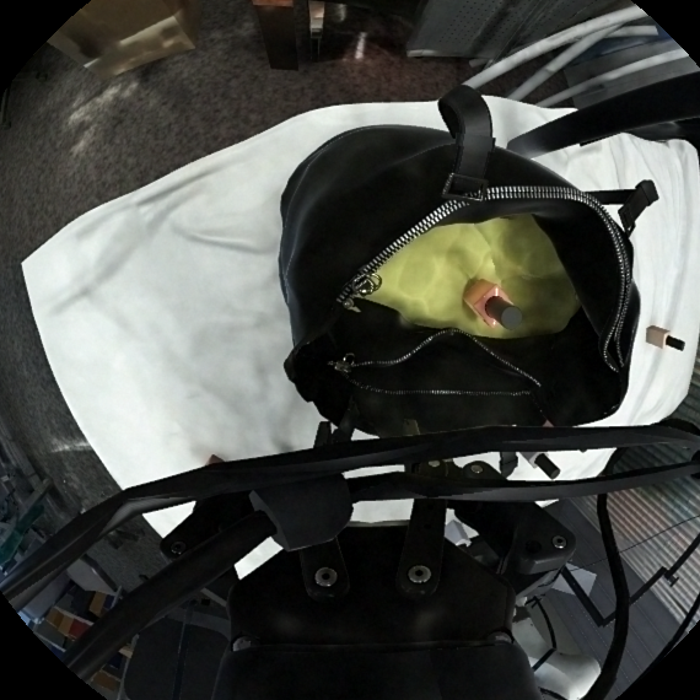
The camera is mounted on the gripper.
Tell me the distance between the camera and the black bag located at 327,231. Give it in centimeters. 14.7
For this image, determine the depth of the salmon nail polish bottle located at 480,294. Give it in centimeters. 22.1
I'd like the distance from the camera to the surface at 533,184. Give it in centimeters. 11.7
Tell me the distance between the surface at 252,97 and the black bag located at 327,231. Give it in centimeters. 114.7
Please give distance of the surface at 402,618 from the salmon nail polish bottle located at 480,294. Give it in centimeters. 22.1
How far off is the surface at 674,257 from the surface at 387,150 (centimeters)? 60.1
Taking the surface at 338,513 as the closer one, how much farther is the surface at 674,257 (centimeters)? 25.4
